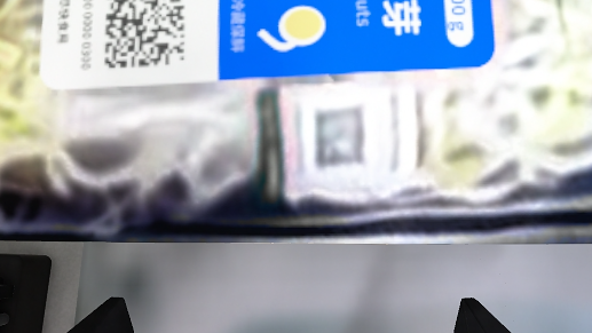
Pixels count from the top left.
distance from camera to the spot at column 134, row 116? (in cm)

10.8

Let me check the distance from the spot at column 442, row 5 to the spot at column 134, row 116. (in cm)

7.2

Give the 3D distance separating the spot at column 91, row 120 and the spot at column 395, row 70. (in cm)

6.8

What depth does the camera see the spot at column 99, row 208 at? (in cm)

11.3

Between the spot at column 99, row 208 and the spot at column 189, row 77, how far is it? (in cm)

3.6

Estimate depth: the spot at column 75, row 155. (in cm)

11.0

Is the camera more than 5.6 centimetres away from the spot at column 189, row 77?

Yep.

